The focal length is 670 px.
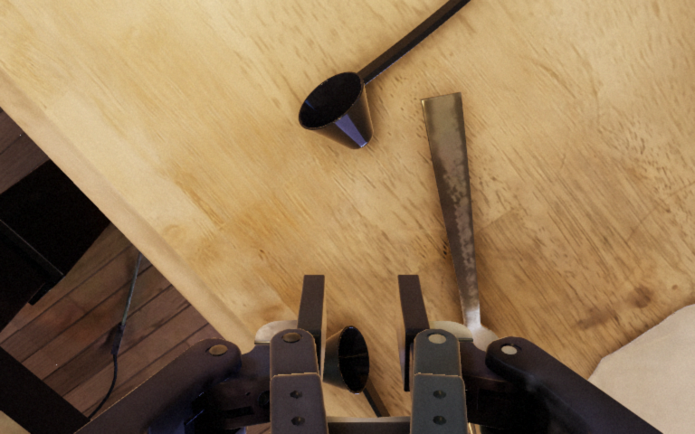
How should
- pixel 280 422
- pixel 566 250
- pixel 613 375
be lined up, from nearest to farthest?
pixel 280 422
pixel 566 250
pixel 613 375

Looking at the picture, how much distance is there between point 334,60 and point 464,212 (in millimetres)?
99

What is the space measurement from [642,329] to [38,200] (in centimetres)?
60.4

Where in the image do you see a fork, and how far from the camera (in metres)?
(448, 172), 0.330 metres

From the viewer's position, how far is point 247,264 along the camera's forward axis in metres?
0.352

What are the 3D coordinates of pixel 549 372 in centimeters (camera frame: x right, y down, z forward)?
(4.9, 3.7, 16.1)

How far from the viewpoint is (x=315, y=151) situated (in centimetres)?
33.0

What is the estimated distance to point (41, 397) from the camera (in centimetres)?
53.1

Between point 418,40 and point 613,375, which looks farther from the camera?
point 613,375

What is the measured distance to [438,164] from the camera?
328 mm

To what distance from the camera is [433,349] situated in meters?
0.170

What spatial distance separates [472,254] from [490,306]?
0.128 ft

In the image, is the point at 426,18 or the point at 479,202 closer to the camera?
the point at 426,18

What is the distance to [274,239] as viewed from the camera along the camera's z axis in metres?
0.347

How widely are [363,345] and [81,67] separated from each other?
20.3 cm

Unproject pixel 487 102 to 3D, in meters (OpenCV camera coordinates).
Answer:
(0.068, -0.055, 0.322)

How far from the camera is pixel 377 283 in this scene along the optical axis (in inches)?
14.06

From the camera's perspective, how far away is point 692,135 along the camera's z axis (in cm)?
32.9
